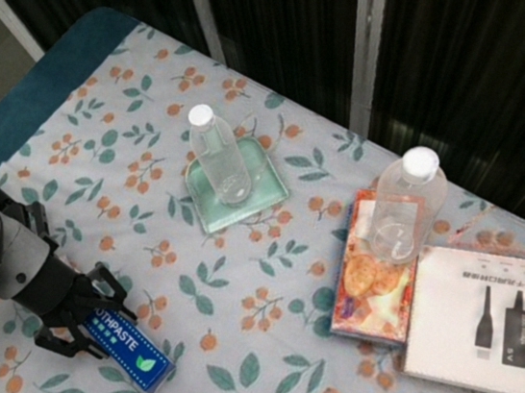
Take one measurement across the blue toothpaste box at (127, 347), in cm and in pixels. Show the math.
True size ≈ 5.3 cm
Edge pixels: (115, 360), (143, 332)
Size in the image = √((143 − 115)² + (360 − 332)²) = 40 px
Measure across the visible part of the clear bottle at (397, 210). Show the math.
True size ≈ 6.2 cm
Edge pixels: (375, 205), (435, 219)
Size in the image = √((435 − 375)² + (219 − 205)²) = 62 px
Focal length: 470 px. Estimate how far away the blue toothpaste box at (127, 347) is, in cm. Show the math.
Depth = focal length × true size ÷ size in the image = 470 × 5.3 ÷ 40 = 62.3 cm
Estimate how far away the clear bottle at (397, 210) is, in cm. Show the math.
Depth = focal length × true size ÷ size in the image = 470 × 6.2 ÷ 62 = 47.0 cm
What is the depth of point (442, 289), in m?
0.589
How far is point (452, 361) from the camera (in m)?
0.557
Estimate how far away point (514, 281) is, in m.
0.573
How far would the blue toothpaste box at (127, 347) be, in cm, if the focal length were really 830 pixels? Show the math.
Depth = focal length × true size ÷ size in the image = 830 × 5.3 ÷ 40 = 110.0 cm
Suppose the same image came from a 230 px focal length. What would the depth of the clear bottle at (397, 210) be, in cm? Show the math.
Depth = focal length × true size ÷ size in the image = 230 × 6.2 ÷ 62 = 23.0 cm
